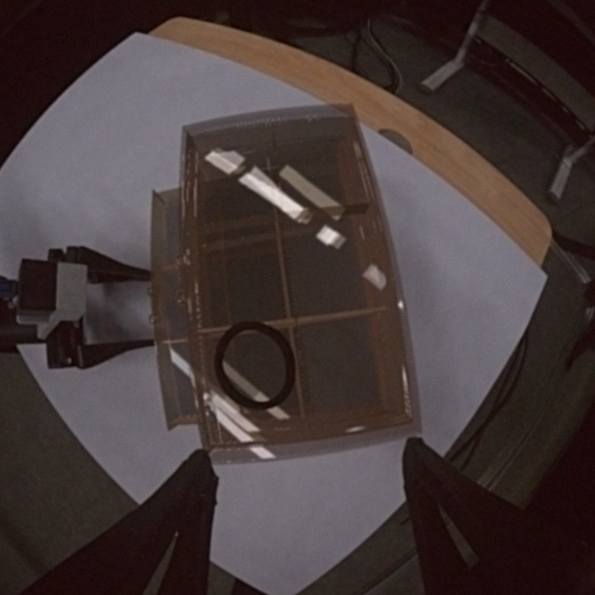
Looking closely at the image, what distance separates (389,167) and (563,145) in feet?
5.210

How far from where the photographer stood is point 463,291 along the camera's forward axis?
0.270 m

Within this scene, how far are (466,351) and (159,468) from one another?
1.092 feet

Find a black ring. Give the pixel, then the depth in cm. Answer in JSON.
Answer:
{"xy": [290, 372], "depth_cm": 15.2}

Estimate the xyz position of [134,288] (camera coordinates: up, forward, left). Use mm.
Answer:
(9, 278, 169)

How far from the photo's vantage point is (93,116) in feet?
1.058

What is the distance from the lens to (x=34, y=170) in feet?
1.027

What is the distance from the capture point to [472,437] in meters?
0.783

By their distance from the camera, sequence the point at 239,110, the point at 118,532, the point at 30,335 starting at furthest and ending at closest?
the point at 239,110
the point at 30,335
the point at 118,532

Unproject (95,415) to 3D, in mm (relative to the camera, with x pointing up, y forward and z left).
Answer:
(-129, 257, 221)

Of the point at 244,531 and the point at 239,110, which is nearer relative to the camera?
the point at 244,531

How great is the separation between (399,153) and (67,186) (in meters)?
0.429

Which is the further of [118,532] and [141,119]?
[141,119]

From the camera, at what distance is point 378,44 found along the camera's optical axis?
3.466 ft

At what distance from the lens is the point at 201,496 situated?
7.5 cm

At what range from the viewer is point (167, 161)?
11.83 inches

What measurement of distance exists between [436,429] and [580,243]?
1125 mm

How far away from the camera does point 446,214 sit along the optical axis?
28.3cm
